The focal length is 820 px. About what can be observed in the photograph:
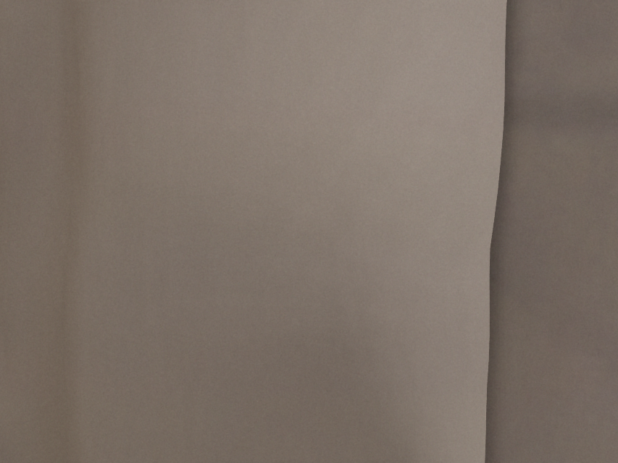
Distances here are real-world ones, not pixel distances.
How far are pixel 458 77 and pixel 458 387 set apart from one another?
0.155 ft

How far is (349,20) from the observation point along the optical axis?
0.113 metres

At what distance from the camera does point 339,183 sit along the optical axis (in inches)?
4.64

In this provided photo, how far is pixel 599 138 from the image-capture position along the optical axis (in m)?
0.120

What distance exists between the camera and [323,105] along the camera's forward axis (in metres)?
0.115

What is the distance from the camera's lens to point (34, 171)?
124mm

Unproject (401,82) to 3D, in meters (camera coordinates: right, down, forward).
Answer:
(0.013, -0.021, 0.116)

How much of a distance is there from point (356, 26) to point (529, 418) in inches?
2.64

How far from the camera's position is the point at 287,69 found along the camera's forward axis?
11.4 cm

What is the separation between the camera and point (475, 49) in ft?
0.382

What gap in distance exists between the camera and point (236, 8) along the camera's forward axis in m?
0.112

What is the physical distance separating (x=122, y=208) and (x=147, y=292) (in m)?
0.013

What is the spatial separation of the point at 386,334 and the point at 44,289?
0.053 metres

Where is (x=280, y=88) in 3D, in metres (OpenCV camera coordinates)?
(-0.004, -0.020, 0.115)

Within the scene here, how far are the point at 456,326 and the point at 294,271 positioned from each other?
27 millimetres

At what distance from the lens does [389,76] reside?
0.378 ft

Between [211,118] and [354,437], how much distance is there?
53mm

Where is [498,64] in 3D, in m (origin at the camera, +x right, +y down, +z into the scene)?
(0.027, -0.024, 0.118)
